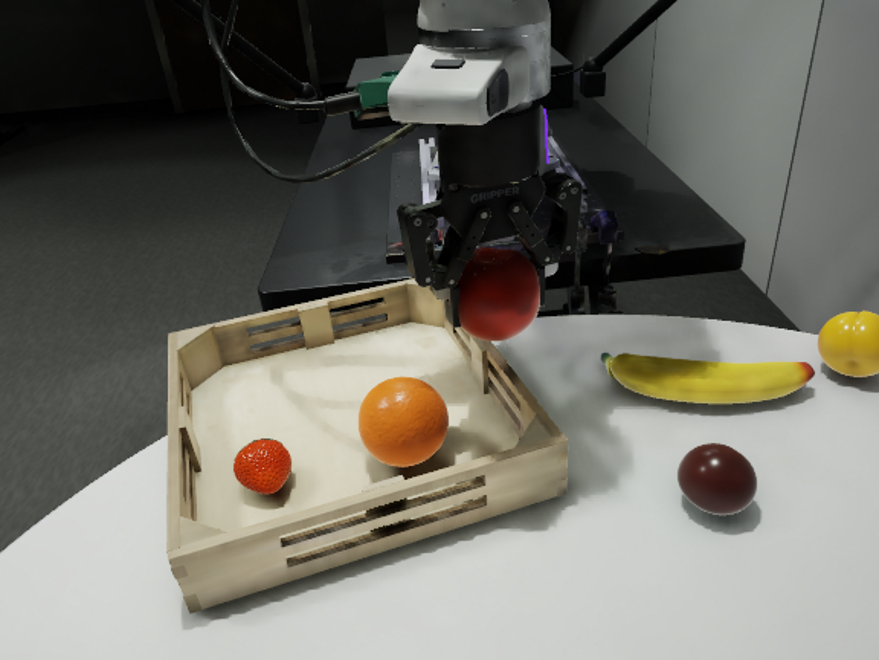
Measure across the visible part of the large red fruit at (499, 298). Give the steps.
Actual span ≈ 7.3 cm
Opposite edges: (499, 249), (499, 340)
Apparent span = 340 − 249 = 91 px
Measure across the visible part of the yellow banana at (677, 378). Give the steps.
Actual span ≈ 16.3 cm
Opposite edges: (609, 375), (802, 385)
Apparent span = √((802 − 609)² + (385 − 375)²) = 193 px
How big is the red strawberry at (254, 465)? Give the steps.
Actual span ≈ 4.3 cm
Opposite edges: (233, 465), (291, 465)
Apparent span = 291 − 233 = 58 px
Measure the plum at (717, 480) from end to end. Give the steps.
Actual span ≈ 5.0 cm
Opposite edges: (717, 443), (717, 514)
Apparent span = 514 − 443 = 71 px
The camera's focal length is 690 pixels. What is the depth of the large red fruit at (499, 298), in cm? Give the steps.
Distance from the camera = focal length × actual span ÷ apparent span = 690 × 7.3 ÷ 91 = 55.4 cm
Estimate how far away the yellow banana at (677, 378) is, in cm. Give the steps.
Distance from the camera = focal length × actual span ÷ apparent span = 690 × 16.3 ÷ 193 = 58.3 cm
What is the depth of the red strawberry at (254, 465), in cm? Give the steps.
Distance from the camera = focal length × actual span ÷ apparent span = 690 × 4.3 ÷ 58 = 51.2 cm
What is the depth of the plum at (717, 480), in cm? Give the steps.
Distance from the camera = focal length × actual span ÷ apparent span = 690 × 5.0 ÷ 71 = 48.6 cm
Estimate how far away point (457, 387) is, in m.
0.647
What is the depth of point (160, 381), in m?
2.035
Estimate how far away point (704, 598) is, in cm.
44.4
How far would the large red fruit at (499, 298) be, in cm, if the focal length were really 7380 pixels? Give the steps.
Distance from the camera = focal length × actual span ÷ apparent span = 7380 × 7.3 ÷ 91 = 592.0 cm
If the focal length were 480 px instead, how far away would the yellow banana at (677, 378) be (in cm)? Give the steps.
Distance from the camera = focal length × actual span ÷ apparent span = 480 × 16.3 ÷ 193 = 40.5 cm
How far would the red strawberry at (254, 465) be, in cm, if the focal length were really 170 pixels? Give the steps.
Distance from the camera = focal length × actual span ÷ apparent span = 170 × 4.3 ÷ 58 = 12.6 cm
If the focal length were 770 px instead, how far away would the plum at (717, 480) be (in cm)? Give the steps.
Distance from the camera = focal length × actual span ÷ apparent span = 770 × 5.0 ÷ 71 = 54.2 cm
